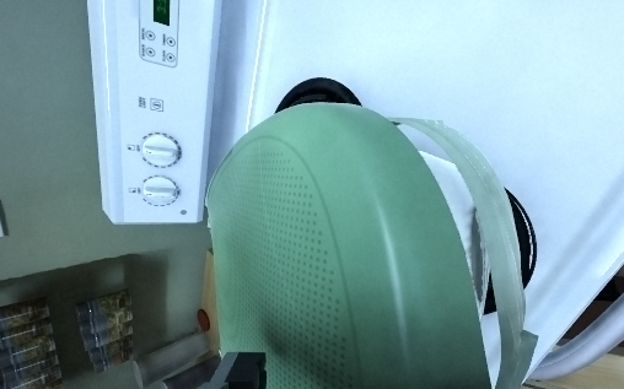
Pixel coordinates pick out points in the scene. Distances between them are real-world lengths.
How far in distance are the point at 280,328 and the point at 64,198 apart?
2.035ft

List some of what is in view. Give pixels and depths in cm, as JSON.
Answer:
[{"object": "stove knob", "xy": [161, 144], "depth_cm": 44.7}, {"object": "cylindrical container", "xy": [161, 367], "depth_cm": 76.7}]

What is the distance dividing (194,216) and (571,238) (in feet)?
1.815

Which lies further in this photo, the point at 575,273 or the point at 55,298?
the point at 55,298

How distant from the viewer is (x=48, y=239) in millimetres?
545

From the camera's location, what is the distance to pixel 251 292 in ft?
0.445

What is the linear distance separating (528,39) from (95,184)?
719 millimetres

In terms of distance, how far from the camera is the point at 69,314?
625 mm

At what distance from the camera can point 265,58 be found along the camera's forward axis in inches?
20.95

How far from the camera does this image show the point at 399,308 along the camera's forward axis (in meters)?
0.078

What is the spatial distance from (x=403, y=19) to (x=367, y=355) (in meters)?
0.391

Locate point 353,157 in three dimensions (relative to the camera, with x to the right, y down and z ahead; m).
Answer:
(0.014, -0.012, 0.088)

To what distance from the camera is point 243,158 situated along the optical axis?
0.153m

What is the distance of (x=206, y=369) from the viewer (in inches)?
30.93

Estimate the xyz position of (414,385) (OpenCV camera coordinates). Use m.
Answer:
(0.032, 0.059, 0.077)

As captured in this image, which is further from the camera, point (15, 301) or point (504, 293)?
point (15, 301)

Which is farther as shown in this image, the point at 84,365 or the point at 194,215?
the point at 84,365

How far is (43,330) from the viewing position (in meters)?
0.531
